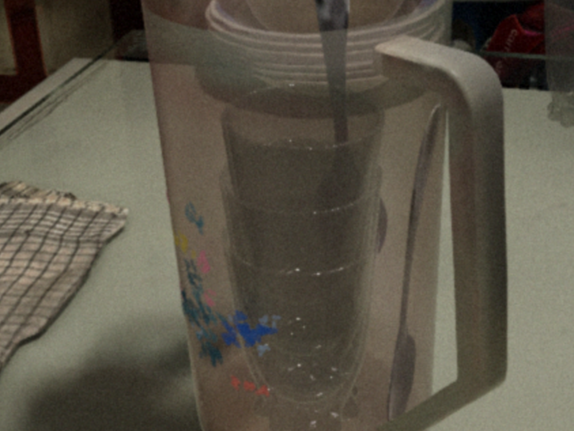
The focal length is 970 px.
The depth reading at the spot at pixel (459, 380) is 39.9 cm.
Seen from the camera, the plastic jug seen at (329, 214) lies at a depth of 39.2 cm.
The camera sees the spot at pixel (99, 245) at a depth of 66.8 cm.
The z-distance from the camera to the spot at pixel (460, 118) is 34.5 cm.
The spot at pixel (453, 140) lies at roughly 35.1 cm from the camera.
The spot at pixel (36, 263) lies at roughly 64.9 cm from the camera.
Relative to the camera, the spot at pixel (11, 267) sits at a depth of 64.6 cm.
